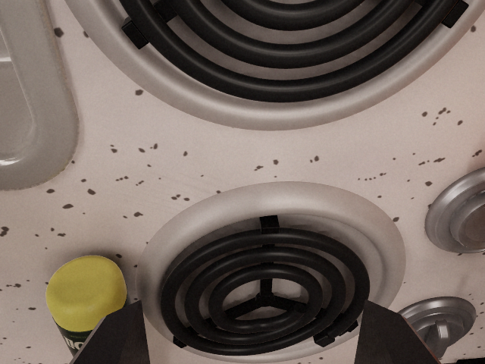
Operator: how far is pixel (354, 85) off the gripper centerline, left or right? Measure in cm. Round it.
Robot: 3 cm right or so.
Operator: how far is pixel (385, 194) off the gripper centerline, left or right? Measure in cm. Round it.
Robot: 6 cm right or so.
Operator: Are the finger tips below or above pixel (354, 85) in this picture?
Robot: In the picture, the finger tips are below pixel (354, 85).
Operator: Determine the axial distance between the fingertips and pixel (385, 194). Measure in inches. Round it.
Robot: Pixel (385, 194) is 3 in ahead.
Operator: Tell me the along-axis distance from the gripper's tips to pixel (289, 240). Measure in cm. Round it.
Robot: 7 cm ahead.
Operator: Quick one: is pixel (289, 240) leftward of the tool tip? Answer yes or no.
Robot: No.
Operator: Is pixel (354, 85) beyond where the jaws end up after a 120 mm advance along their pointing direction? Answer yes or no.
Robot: No.
